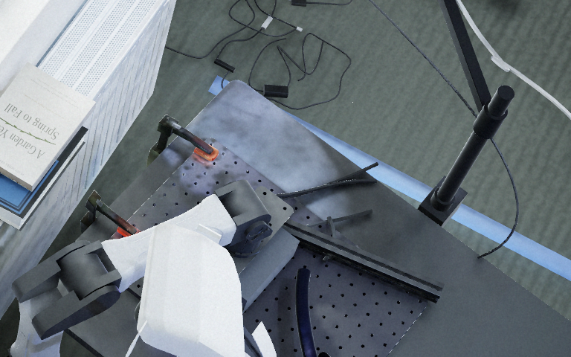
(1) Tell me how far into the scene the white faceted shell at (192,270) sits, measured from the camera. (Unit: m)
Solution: The depth is 2.00 metres.
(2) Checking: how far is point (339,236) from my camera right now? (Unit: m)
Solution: The depth is 2.53 metres.
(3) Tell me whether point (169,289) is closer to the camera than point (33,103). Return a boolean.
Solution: True
